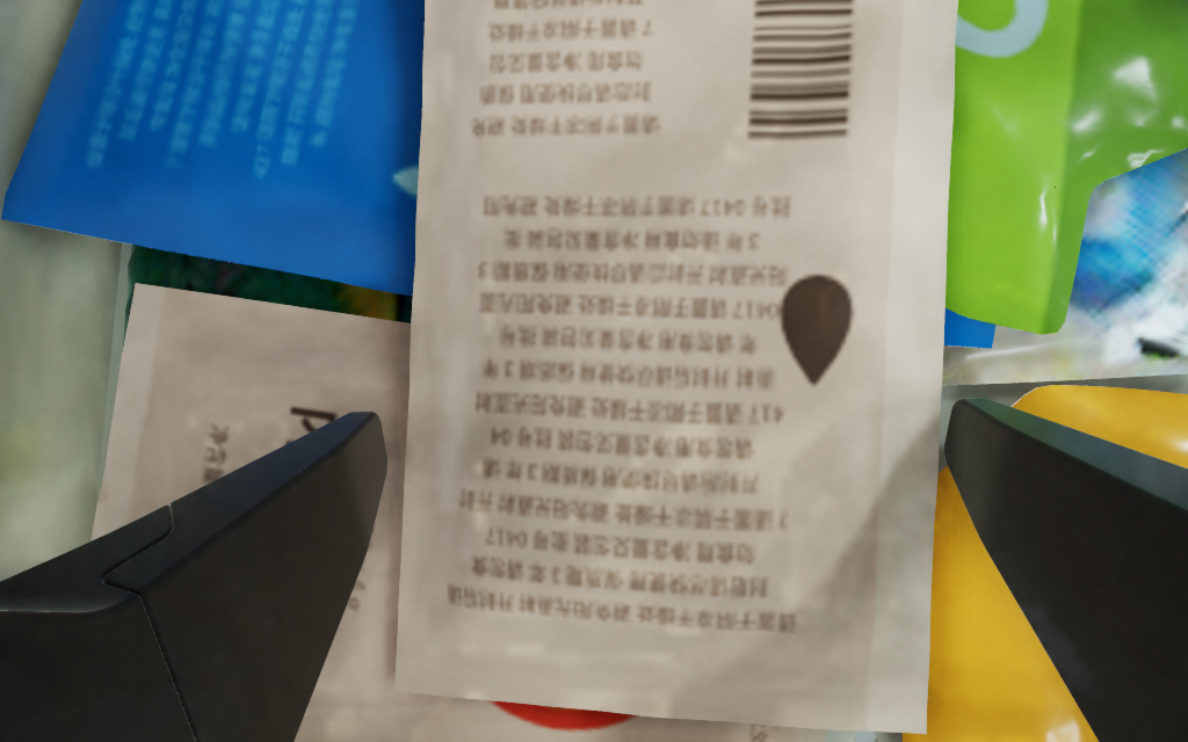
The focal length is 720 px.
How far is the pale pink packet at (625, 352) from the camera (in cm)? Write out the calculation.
True size ~ 8.4 cm
Opposite edges: (410, 343), (943, 367)
Size in pixels = sqrt((943 - 410)**2 + (367 - 343)**2) = 534 px
Distance from the camera = focal length * true size / size in pixels = 720 * 8.4 / 534 = 11.3 cm
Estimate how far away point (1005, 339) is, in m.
0.125
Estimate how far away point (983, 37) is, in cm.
12.0
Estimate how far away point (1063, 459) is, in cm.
8.5
